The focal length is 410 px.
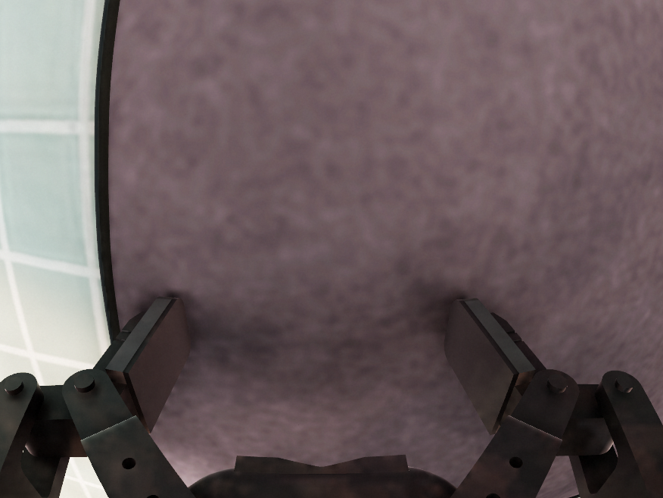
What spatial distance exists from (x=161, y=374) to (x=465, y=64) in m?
0.115

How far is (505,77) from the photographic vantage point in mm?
95

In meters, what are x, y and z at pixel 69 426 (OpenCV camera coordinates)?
(-0.058, 0.041, 0.073)

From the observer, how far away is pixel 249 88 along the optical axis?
9.4cm

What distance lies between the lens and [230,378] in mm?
133

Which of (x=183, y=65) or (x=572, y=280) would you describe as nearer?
(x=183, y=65)

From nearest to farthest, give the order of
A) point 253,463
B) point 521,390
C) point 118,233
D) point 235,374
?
point 253,463
point 521,390
point 118,233
point 235,374

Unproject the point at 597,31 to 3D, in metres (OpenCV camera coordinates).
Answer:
(0.077, -0.061, 0.088)

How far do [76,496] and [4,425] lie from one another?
0.188m

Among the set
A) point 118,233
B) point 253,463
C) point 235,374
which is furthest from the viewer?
point 235,374

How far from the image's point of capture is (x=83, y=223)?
11.2cm

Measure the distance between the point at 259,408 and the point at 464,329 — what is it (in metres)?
0.078

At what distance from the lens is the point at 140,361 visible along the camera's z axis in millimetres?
89

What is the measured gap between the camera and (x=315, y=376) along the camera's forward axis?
0.133 metres

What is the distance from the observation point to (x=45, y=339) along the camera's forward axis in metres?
0.132

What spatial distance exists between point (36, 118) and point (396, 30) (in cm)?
10.7

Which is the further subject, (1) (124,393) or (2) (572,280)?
(2) (572,280)

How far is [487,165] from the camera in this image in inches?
4.13

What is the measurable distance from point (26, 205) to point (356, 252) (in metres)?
0.109

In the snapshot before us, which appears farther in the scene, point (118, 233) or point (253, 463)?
point (118, 233)

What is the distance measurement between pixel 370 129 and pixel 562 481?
0.214 metres

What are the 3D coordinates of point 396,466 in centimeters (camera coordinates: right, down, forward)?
(1.2, 3.9, 6.6)

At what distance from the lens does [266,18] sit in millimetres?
87
